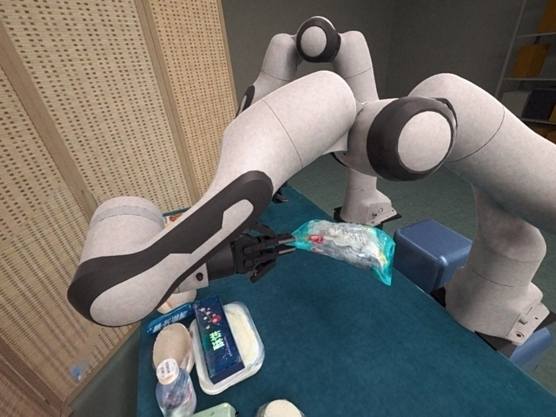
[request] Ranking the blue tube @ (174,317) and the dark blue box @ (212,316) by distance from the camera, which comes out farther?
[reply] the blue tube
[request] In this image, is the dark blue box @ (212,316) narrower than 37 millimetres?
[reply] no
[request] How far away does the snack bag sit from the point where this was shot in millimeters?
[reply] 506 millimetres
